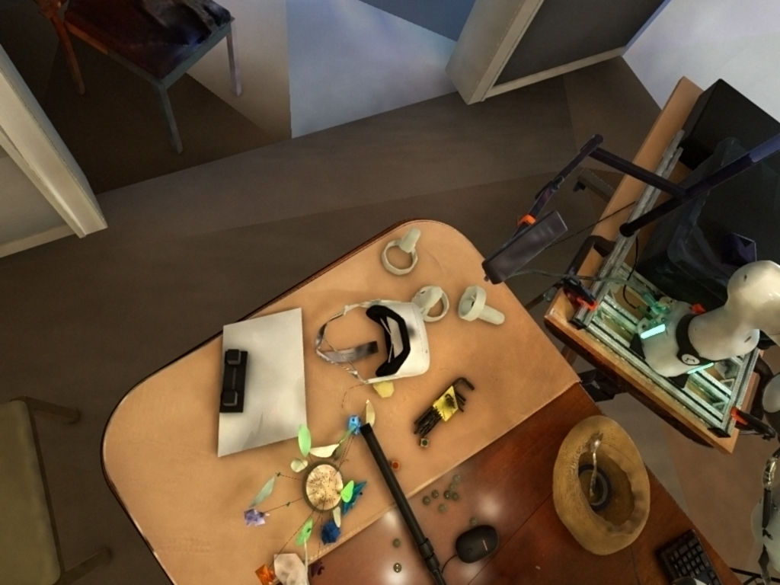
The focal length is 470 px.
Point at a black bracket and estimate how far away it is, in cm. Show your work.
Pixel: (230, 376)
Endpoints: (231, 413), (236, 348)
Span in the image = √((236 - 231)² + (413 - 348)²) = 65 px
Real span ≈ 13.7 cm
Distance from the camera = focal length × real span / span in the image = 470 × 13.7 / 65 = 99.1 cm
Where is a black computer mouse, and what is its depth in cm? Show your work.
Pixel: (469, 540)
Endpoints: (457, 552), (498, 534)
Span in the image = √((498 - 457)² + (552 - 534)²) = 45 px
Real span ≈ 10.6 cm
Distance from the camera = focal length × real span / span in the image = 470 × 10.6 / 45 = 110.7 cm
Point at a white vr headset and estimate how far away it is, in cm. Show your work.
Pixel: (407, 316)
Endpoints: (364, 301), (377, 381)
Span in the image = √((377 - 364)² + (381 - 301)²) = 81 px
Real span ≈ 19.4 cm
Distance from the camera = focal length × real span / span in the image = 470 × 19.4 / 81 = 112.6 cm
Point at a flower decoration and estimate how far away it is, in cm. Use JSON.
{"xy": [316, 482], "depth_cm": 99.5}
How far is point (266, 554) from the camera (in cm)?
97.8
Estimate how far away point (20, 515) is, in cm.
117.5
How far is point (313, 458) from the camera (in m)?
1.060
